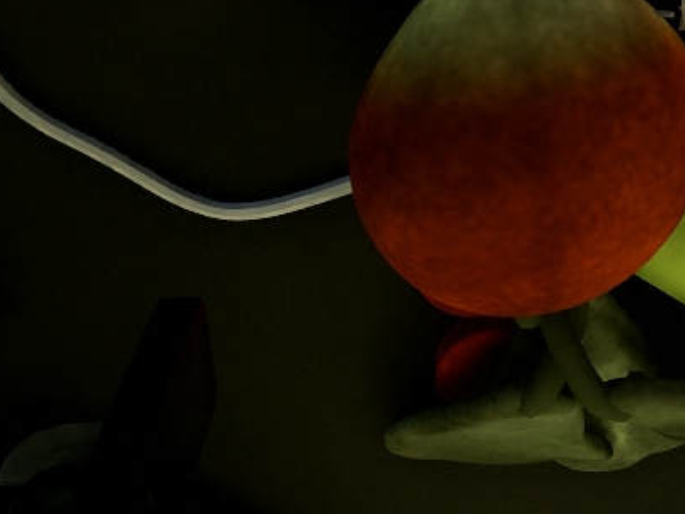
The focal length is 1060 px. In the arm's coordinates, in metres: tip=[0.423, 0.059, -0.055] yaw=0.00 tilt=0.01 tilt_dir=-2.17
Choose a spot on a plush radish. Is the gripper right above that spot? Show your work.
Plush radish: at (527, 68)
Going straight down, the gripper lands at: (470, 222)
Offset right in the picture ~ 0.010 m
Offset up in the picture ~ 0.026 m
Picture right, in the arm's axes = (cos(yaw), sin(yaw)) = (cos(0.00), sin(0.00)) = (1.000, 0.000)
Picture up, in the arm's axes = (-sin(yaw), cos(yaw)) = (0.000, 1.000)
Move = offset right * picture right + offset up * picture up = 0.010 * (1.000, 0.000) + 0.026 * (0.000, 1.000) = (0.010, 0.026) m
Target = tip + move = (0.423, 0.059) + (0.010, 0.026) = (0.433, 0.085) m
Length of the move = sqrt(0.010**2 + 0.026**2) = 0.028 m
Lined up (within 0.02 m)? 0.028 >= 0.02, so no
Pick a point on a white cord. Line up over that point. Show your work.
White cord: at (115, 159)
Going straight down, the gripper lands at: (470, 222)
Offset right in the picture ~ -0.092 m
Offset up in the picture ~ -0.028 m, after correcting for the viewing angle (in raw pixels, the point is above the landing spot)
Picture right, in the arm's axes = (cos(yaw), sin(yaw)) = (cos(0.00), sin(0.00)) = (1.000, 0.000)
Picture up, in the arm's axes = (-sin(yaw), cos(yaw)) = (0.000, 1.000)
Move = offset right * picture right + offset up * picture up = -0.092 * (1.000, 0.000) + (-0.028) * (0.000, 1.000) = (-0.092, -0.028) m
Target = tip + move = (0.423, 0.059) + (-0.092, -0.028) = (0.331, 0.031) m
Length of the move = sqrt((-0.092)**2 + (-0.028)**2) = 0.096 m
Lined up before moving (within 0.02 m)? 0.096 >= 0.02, so no
